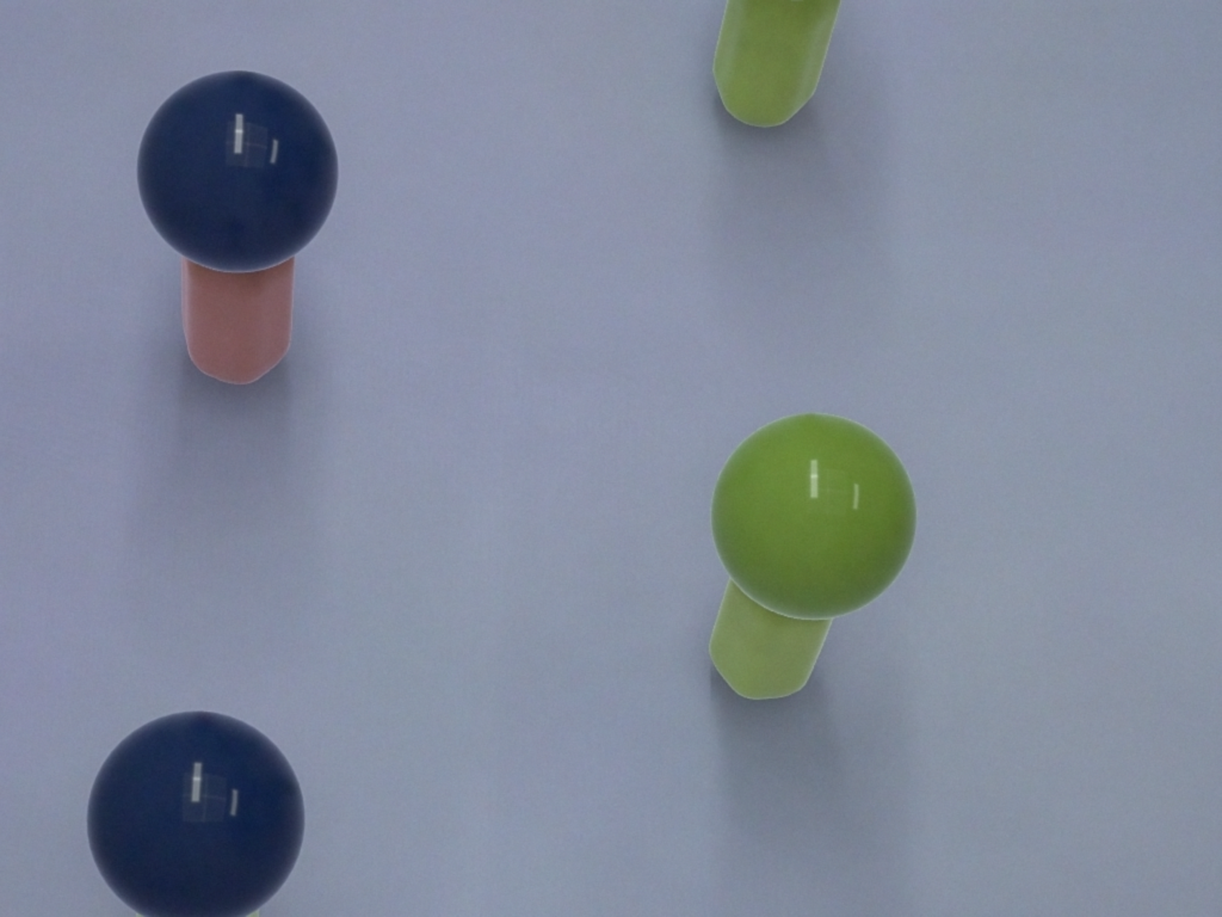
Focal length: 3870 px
### Is the green ball at (x=777, y=498)'s width bigger than 1.8 cm? Return a boolean.
True

### For this image, determine the depth of the blue ball at (x=229, y=197). (Unit: centimeters) Tell me briefly.
The distance between the lens and the blue ball at (x=229, y=197) is 65 cm.

### How much is the width of the blue ball at (x=229, y=197), in centimeters? Tell me briefly.
For the blue ball at (x=229, y=197), the width is 3 cm.

